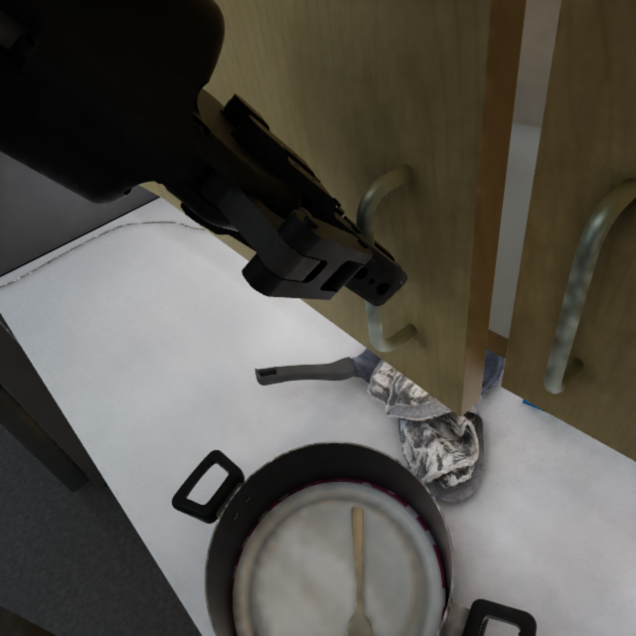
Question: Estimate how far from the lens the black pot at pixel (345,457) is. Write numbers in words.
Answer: Five hundred sixty-three millimetres

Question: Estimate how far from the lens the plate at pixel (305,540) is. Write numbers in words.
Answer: Five hundred thirty-nine millimetres

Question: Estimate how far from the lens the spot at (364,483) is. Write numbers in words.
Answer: Five hundred eighty-six millimetres

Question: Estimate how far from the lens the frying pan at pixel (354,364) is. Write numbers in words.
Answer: Seven hundred thirteen millimetres

